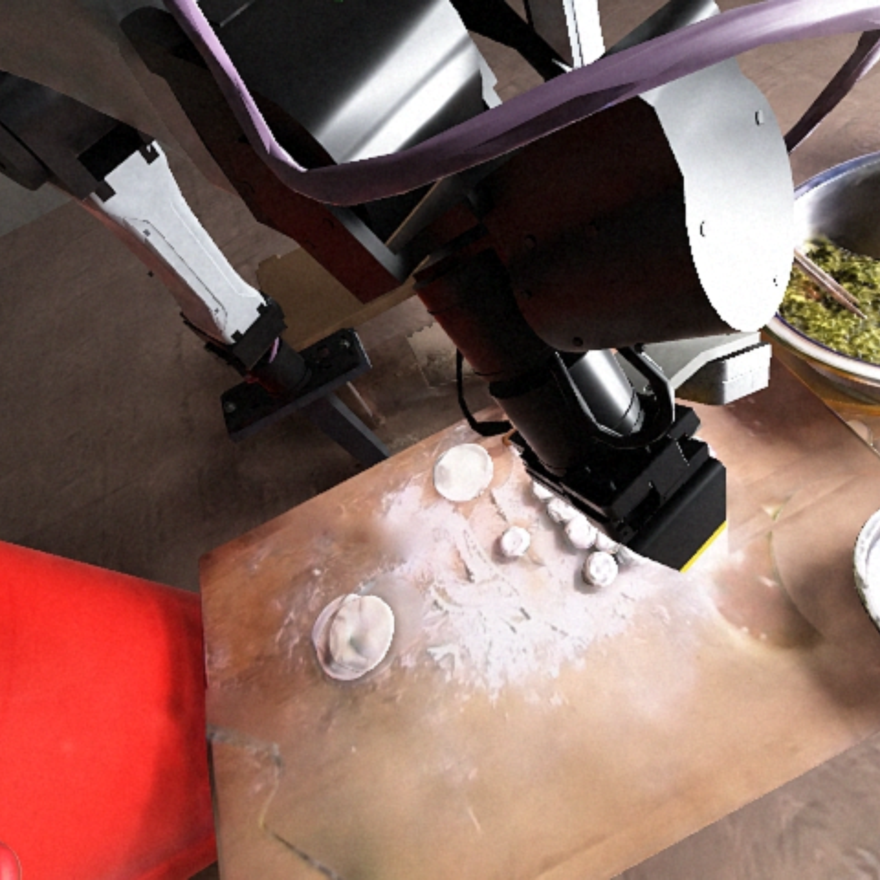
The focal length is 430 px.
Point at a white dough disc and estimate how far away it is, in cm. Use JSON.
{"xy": [468, 475], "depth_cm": 48.3}
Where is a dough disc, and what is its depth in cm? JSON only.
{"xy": [354, 644], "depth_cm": 41.9}
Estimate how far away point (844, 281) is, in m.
0.491
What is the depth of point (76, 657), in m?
0.389
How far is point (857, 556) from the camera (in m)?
0.337
